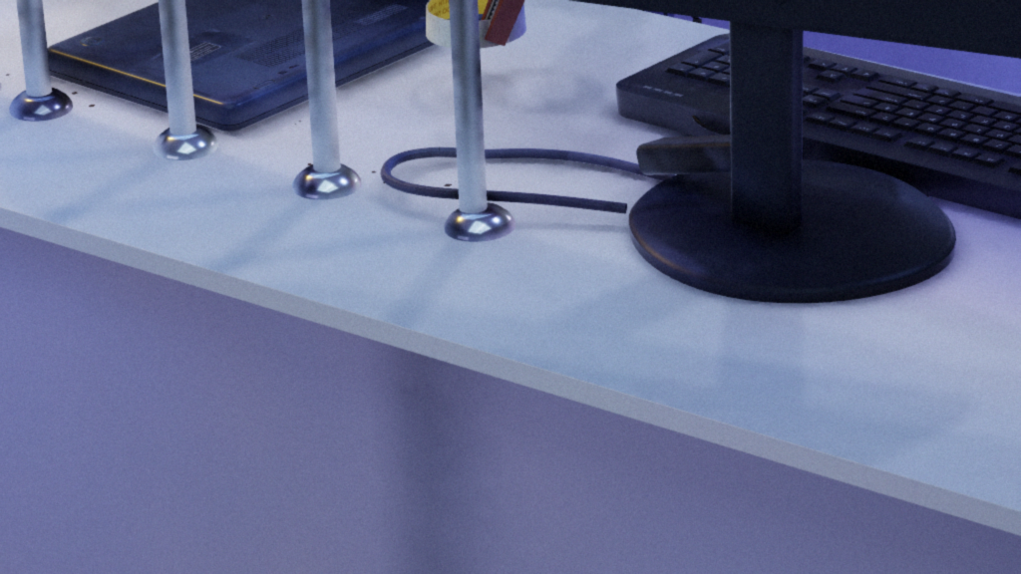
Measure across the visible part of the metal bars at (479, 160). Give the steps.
Actual size ≈ 16.0 cm
Edge pixels: (479, 29), (479, 242)
Size in the image = 242 − 29 = 213 px
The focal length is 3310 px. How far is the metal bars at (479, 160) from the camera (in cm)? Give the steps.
Depth = focal length × actual size / size in the image = 3310 × 16.0 / 213 = 248.6 cm
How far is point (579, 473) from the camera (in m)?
2.357
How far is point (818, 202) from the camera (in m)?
2.444
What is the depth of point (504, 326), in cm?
233.1
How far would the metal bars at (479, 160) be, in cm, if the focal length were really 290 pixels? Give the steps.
Depth = focal length × actual size / size in the image = 290 × 16.0 / 213 = 21.8 cm
